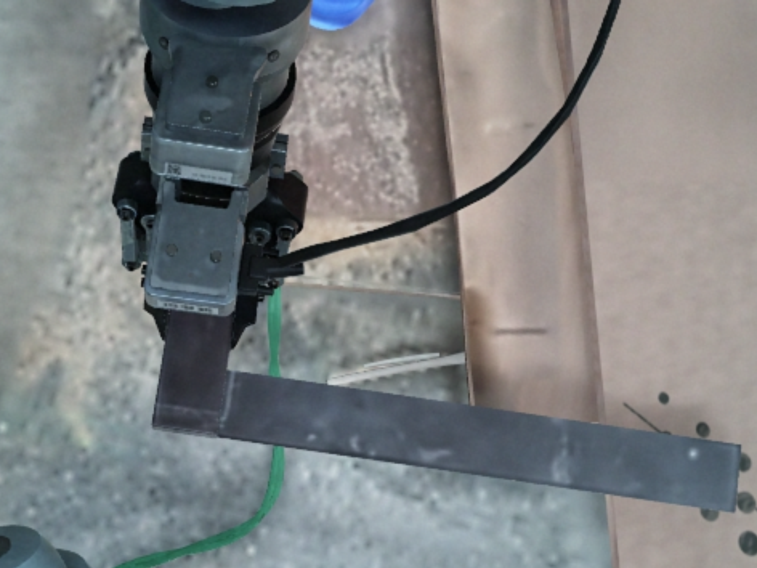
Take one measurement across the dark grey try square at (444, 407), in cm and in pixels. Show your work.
True size ≈ 30.5 cm
Edges: (160, 367), (740, 450)
Size in pixels = √((740 - 160)² + (450 - 367)²) = 586 px
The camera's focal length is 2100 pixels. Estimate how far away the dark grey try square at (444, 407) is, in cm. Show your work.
Depth = focal length · true size / size in pixels = 2100 · 30.5 / 586 = 109.3 cm
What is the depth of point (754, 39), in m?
1.215
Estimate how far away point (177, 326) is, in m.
1.091
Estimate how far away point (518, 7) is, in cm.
124.6
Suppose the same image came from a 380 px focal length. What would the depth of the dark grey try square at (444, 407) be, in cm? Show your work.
Depth = focal length · true size / size in pixels = 380 · 30.5 / 586 = 19.8 cm
